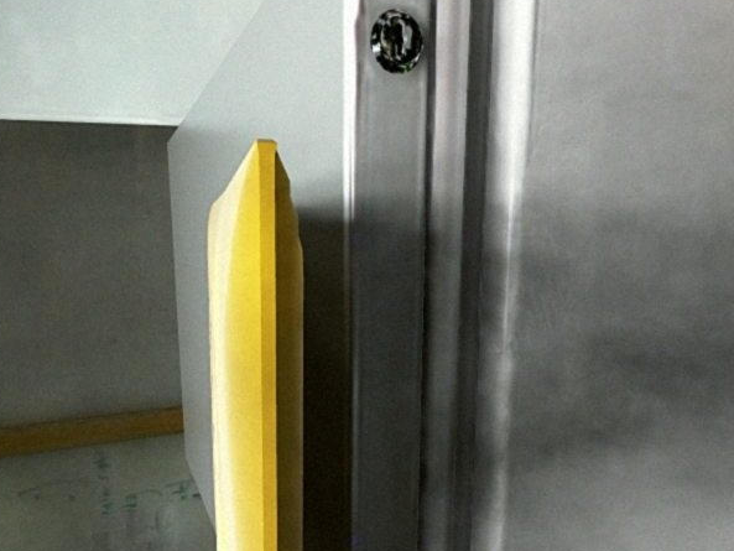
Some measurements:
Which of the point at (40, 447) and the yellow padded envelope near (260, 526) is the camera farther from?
the point at (40, 447)
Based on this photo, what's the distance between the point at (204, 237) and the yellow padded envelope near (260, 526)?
0.372 metres
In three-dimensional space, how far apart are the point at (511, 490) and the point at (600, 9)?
0.188 metres
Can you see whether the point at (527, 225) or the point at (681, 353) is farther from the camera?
the point at (681, 353)
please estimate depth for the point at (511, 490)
0.227 metres
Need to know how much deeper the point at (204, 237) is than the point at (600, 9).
0.195 metres
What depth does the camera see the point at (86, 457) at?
0.901 metres
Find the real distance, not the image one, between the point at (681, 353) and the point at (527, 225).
0.107 metres
